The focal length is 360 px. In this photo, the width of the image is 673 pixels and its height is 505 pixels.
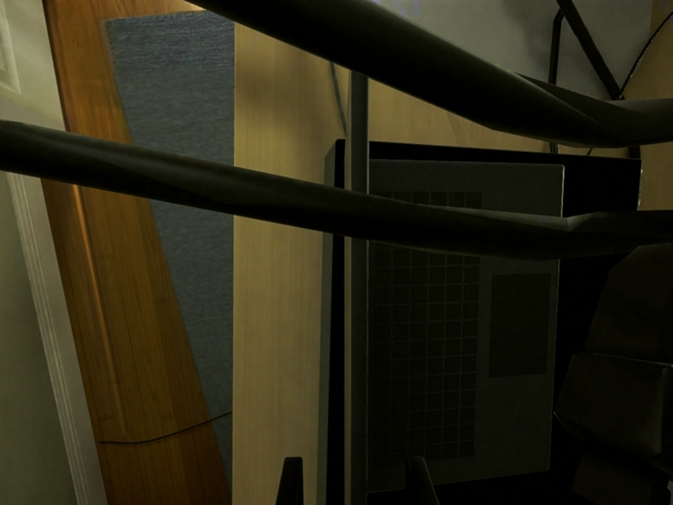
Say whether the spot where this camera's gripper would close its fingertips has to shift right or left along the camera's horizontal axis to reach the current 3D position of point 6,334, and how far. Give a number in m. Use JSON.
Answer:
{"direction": "left", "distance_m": 0.902}

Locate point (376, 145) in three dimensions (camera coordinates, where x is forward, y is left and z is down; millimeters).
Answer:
(354, -40, -106)

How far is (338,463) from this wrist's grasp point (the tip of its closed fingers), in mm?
257

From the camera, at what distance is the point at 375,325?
35.2cm

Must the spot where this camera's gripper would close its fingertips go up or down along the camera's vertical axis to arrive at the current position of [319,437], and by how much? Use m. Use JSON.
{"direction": "down", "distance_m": 0.137}

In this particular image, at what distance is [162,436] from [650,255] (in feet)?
5.202

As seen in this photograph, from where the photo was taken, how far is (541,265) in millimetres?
377

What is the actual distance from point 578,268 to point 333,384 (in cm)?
30.2

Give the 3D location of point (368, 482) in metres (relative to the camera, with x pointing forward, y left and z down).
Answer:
(0.365, -0.033, 0.236)

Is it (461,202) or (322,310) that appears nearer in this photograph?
(461,202)

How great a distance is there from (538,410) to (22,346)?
4.219ft

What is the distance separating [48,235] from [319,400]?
1206 millimetres

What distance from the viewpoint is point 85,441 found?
4.017 ft

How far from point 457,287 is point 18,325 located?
4.032 ft

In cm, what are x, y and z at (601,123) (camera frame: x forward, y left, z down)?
(3.5, -2.6, -1.3)

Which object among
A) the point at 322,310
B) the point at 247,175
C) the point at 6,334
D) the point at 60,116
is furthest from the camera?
the point at 60,116

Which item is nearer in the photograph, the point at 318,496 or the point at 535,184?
the point at 535,184

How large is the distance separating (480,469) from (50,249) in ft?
4.536

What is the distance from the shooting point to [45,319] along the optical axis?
111.6 centimetres

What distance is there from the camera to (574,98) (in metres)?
0.034

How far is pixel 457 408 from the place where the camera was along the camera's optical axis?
37.4 cm

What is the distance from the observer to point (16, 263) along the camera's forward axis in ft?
3.410

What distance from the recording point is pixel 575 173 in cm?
39.2

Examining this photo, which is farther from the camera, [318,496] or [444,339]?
[318,496]

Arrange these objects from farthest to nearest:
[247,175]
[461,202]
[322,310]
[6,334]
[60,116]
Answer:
[60,116] → [6,334] → [322,310] → [461,202] → [247,175]

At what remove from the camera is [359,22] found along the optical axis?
0.084 ft

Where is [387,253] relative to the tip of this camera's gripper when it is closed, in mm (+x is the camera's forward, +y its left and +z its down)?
(197, -42, -93)
